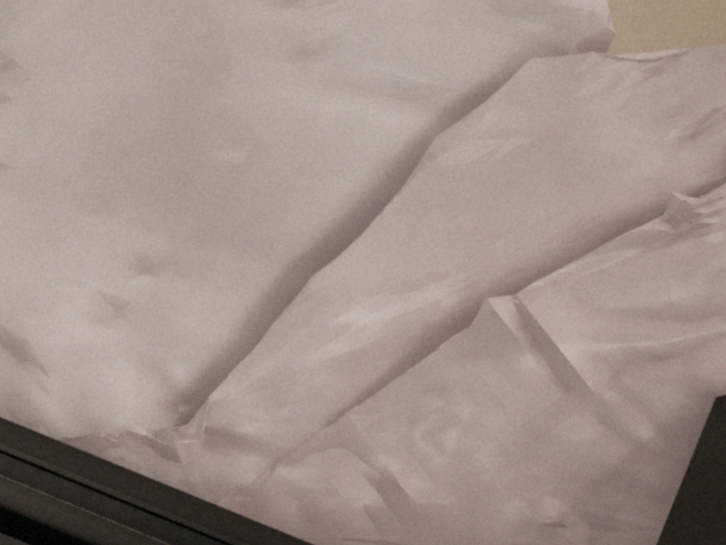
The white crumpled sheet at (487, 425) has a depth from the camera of 66 cm.
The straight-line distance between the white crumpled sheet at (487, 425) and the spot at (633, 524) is 3 cm.
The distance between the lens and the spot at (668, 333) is 67 cm.
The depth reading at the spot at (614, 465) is 66 cm.
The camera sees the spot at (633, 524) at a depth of 66 cm.
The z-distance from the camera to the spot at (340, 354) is 67 cm.
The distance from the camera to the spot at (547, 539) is 66 cm.
